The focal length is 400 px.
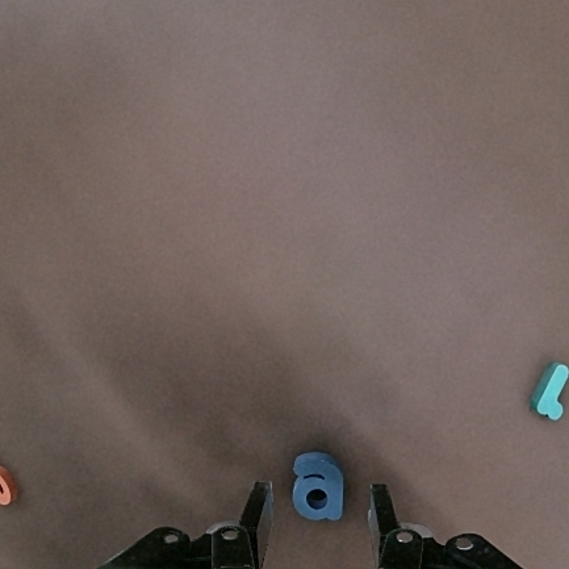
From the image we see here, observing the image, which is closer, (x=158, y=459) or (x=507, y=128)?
(x=507, y=128)

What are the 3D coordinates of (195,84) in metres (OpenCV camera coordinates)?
(-0.046, -0.098, 0.180)

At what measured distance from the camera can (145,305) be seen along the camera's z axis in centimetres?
18.4

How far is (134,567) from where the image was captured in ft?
0.293

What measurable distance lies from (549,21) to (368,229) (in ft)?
0.544

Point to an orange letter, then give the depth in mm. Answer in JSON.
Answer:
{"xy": [5, 485], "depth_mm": 191}

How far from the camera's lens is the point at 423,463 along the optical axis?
170 mm

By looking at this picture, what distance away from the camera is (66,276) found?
19.0cm

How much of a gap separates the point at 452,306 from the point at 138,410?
0.158 metres

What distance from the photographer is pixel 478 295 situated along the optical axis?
6.55 inches

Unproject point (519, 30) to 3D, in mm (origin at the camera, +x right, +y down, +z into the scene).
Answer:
(121, -138, 160)

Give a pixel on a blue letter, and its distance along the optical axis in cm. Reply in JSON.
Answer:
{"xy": [308, 469], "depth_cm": 16.8}

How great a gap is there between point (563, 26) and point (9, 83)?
0.332 metres

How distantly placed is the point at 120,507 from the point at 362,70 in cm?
25.9

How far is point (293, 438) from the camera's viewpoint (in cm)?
17.7

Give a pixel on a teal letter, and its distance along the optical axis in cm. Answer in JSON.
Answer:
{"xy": [553, 410], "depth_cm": 15.4}

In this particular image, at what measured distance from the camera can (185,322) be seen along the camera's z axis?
0.597 ft

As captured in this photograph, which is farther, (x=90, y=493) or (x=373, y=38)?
(x=90, y=493)

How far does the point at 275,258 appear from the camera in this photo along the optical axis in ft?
0.580
